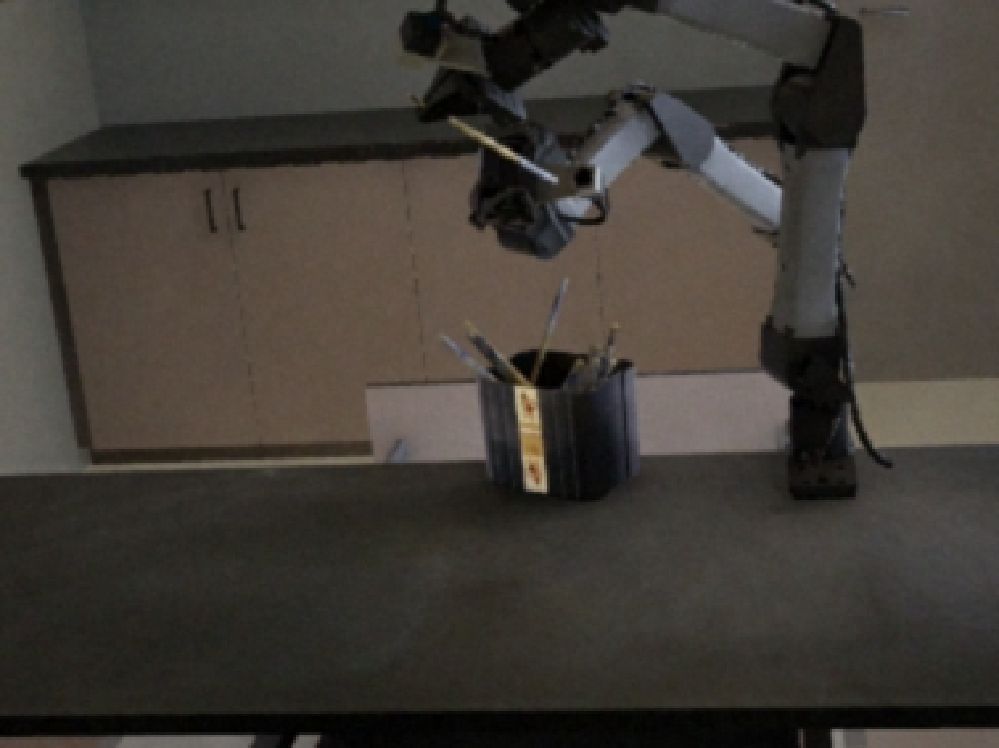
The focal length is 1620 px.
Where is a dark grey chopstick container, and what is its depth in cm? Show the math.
Location: (588, 432)
Opposite edges: (483, 429), (636, 422)
Span in the image = sqrt((636 - 483)^2 + (429 - 422)^2) = 153 px
Physical span: about 16.3 cm
Depth = focal length * physical span / span in the image = 1620 * 16.3 / 153 = 172.6 cm
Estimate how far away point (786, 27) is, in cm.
157.2
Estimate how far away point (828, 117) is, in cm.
158.8
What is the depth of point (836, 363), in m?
1.680
